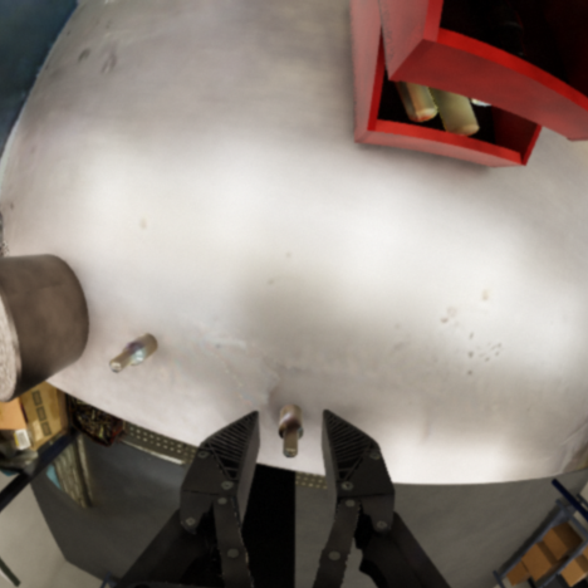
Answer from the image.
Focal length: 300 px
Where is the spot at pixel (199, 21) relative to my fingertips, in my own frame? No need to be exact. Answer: 3 inches left / 11 inches up / 1 inch forward
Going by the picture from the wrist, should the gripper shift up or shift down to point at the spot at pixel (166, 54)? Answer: Up
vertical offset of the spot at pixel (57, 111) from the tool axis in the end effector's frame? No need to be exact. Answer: 9 inches up
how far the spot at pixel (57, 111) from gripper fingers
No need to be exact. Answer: 12 inches
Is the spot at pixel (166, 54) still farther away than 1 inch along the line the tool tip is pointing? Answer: Nope
